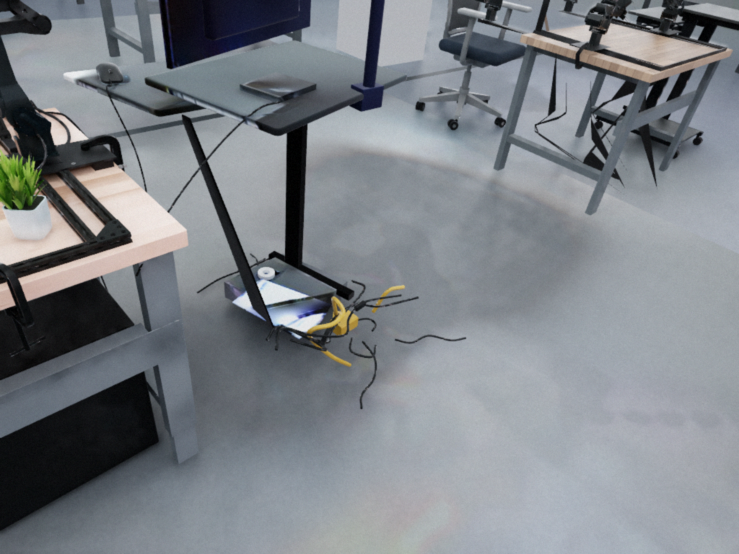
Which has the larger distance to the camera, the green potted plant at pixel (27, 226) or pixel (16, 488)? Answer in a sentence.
Pixel (16, 488) is the more distant one.

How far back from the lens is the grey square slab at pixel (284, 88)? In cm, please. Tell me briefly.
Maybe 134 cm.

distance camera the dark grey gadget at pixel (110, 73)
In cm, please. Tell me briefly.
Estimated at 149 cm.

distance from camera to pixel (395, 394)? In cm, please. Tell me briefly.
Close to 186 cm.

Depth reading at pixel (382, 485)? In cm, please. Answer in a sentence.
I'd say 158 cm.

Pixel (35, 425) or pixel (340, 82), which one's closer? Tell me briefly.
Closer: pixel (35, 425)

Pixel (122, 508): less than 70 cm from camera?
nope

